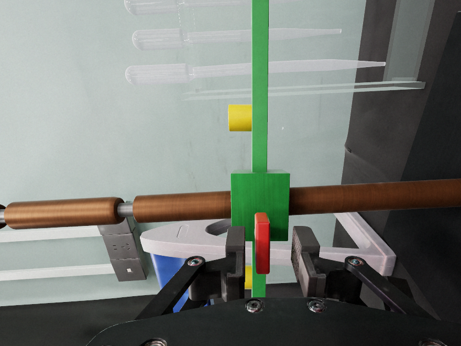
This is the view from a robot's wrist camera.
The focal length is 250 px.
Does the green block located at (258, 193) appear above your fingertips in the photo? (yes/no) Yes.
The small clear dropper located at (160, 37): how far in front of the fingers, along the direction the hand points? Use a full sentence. Ignoring sideways offset, the small clear dropper located at (160, 37) is ahead of the fingertips along the approach axis by 0.117 meters.
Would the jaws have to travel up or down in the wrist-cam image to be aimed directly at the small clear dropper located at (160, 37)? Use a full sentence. Judging by the wrist camera, the tool tip reaches alignment with the small clear dropper located at (160, 37) by moving up.
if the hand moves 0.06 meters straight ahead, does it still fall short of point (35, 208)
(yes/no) No
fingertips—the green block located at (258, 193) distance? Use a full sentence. The distance from the fingertips to the green block is 0.028 meters.
